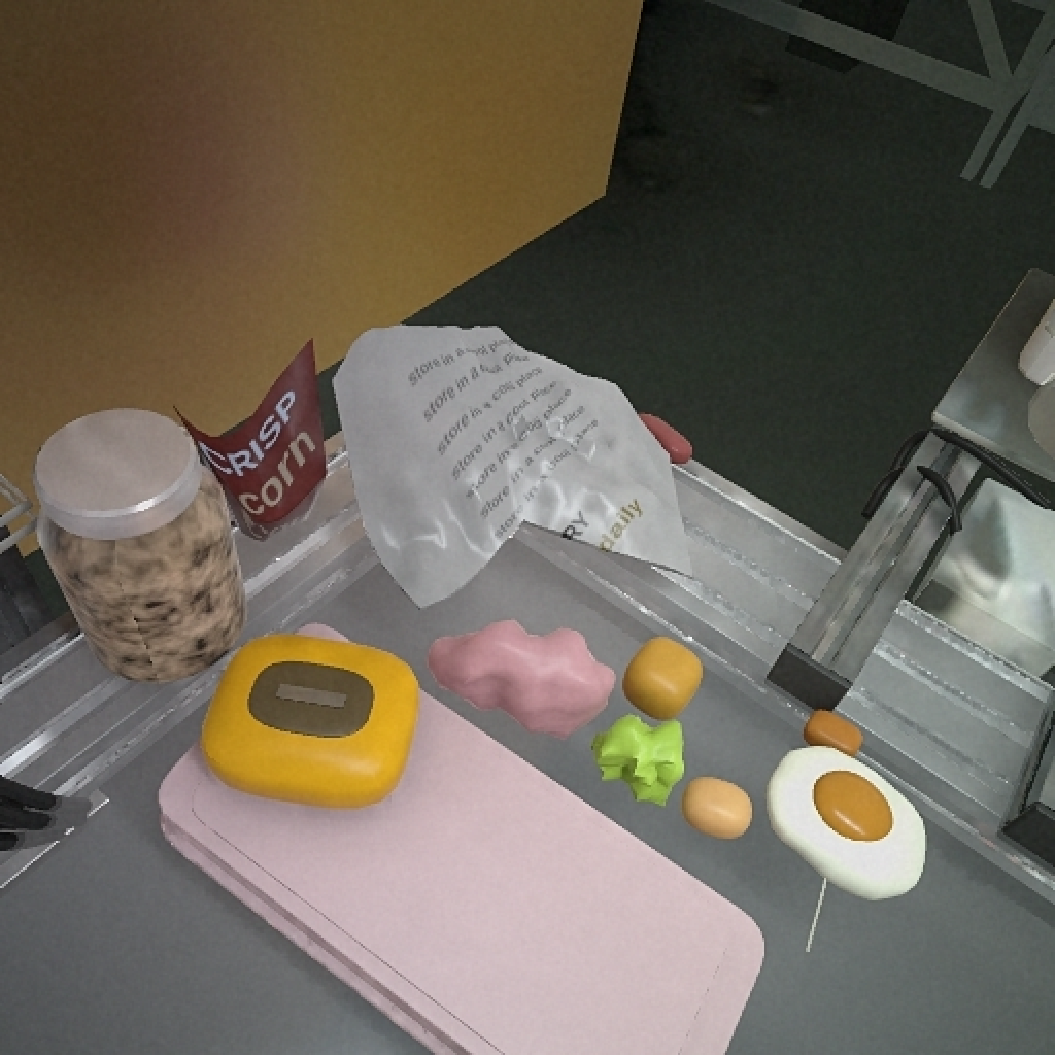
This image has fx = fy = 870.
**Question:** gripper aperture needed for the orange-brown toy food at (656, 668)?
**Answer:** About 28 mm.

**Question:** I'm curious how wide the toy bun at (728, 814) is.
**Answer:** About 25 mm.

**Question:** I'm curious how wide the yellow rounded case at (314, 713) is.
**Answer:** About 67 mm.

